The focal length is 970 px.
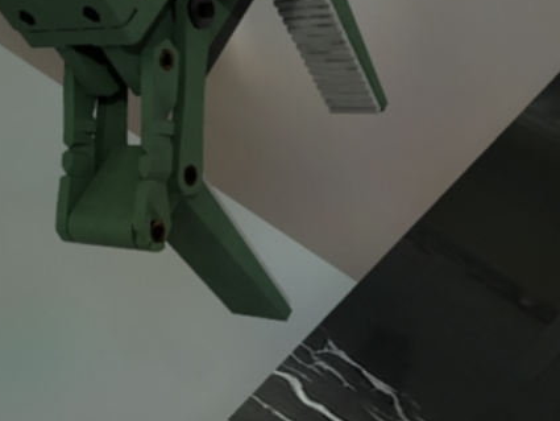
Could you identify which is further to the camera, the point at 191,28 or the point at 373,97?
the point at 373,97

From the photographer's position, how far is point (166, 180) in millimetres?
264

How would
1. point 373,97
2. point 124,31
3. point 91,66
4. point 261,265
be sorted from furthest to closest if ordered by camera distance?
point 373,97 → point 261,265 → point 91,66 → point 124,31

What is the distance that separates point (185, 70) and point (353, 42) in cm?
10.3

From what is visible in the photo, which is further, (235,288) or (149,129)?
(235,288)

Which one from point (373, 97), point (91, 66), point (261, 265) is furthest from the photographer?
point (373, 97)

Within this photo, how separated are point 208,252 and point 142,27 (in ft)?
0.273

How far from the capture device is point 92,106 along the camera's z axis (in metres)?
0.279

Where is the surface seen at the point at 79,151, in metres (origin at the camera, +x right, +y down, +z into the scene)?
(-0.057, -0.017, 0.275)

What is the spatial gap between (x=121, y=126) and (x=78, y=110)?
1.8 centimetres

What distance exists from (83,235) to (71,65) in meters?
0.047

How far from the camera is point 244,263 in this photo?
0.303 metres

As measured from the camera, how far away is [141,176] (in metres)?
0.270

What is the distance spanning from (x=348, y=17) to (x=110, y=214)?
0.424ft

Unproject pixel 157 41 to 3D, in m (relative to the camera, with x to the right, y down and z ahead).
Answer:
(-0.033, -0.045, 0.259)

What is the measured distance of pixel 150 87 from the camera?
255 millimetres

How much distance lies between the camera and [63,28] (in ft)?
0.823

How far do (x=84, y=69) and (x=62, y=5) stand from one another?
0.026 meters

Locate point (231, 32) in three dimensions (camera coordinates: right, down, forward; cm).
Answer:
(-1.5, -5.3, 28.9)

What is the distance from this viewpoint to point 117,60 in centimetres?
25.5

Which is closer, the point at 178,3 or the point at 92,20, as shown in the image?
the point at 92,20

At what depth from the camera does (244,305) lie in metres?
0.328

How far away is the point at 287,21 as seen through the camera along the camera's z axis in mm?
351
